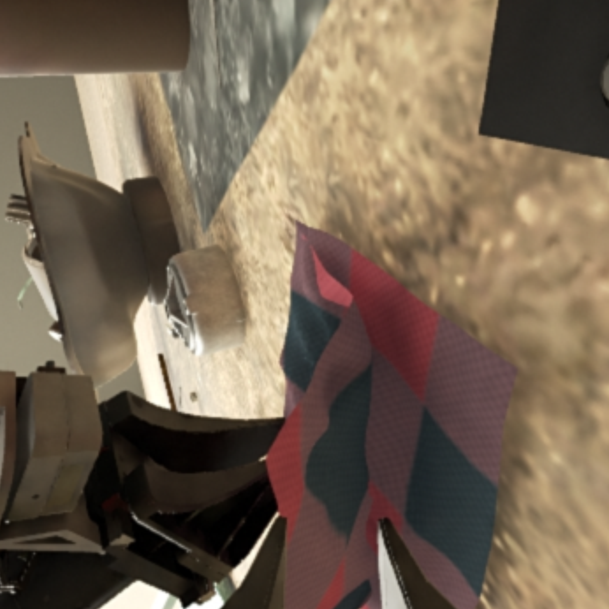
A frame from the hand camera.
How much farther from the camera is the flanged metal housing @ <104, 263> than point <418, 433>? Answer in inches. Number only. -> 14.4
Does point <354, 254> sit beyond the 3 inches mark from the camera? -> yes
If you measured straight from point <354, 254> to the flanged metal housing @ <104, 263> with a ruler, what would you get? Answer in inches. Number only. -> 17.8
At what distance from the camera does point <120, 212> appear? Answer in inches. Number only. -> 23.8
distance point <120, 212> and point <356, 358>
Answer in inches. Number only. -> 20.5
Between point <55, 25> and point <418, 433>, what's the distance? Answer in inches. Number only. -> 14.1
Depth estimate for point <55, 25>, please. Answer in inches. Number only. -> 12.0
